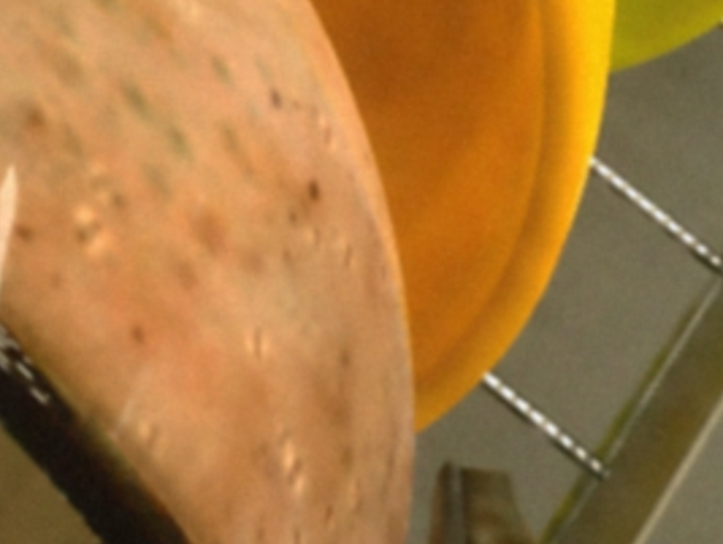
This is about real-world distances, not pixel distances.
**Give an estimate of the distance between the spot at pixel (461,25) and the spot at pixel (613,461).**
56 mm

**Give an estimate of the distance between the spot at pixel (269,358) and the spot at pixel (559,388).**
202 mm

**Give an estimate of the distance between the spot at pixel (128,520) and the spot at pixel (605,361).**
221 mm

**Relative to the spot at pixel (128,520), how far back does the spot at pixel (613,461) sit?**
143 mm

